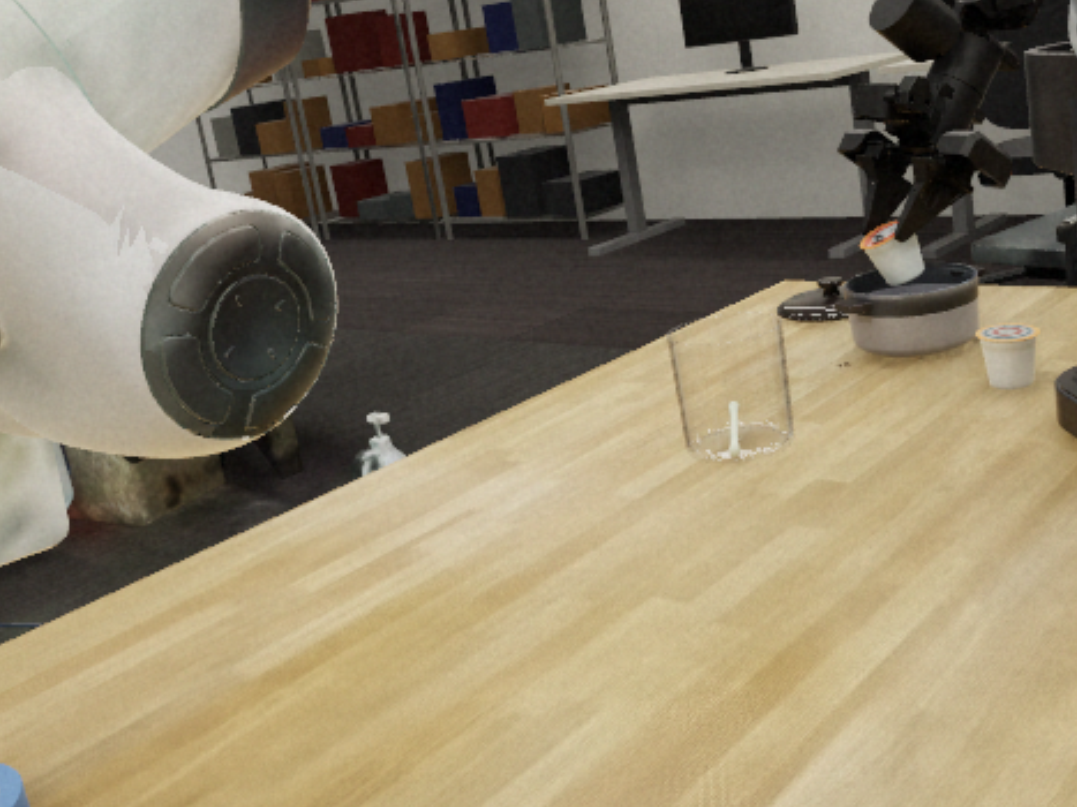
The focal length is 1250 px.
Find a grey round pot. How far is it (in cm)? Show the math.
Position in the image: (939, 300)
Endpoints: (835, 310), (979, 310)
Size in the image = 979 - 835 = 144 px
Physical size ≈ 13.1 cm
Distance = focal length * physical size / size in the image = 1250 * 13.1 / 144 = 113.7 cm
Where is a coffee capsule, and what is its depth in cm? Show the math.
Position in the image: (895, 254)
Endpoints: (877, 228), (915, 277)
Size in the image = sqrt((915 - 877)^2 + (277 - 228)^2) = 62 px
Physical size ≈ 5.9 cm
Distance = focal length * physical size / size in the image = 1250 * 5.9 / 62 = 119.0 cm
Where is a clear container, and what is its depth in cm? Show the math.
Position in the image: (718, 351)
Endpoints: (678, 397), (788, 378)
Size in the image = sqrt((788 - 678)^2 + (397 - 378)^2) = 112 px
Physical size ≈ 8.4 cm
Distance = focal length * physical size / size in the image = 1250 * 8.4 / 112 = 93.8 cm
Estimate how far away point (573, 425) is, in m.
1.08
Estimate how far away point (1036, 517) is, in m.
0.77
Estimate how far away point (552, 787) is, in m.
0.57
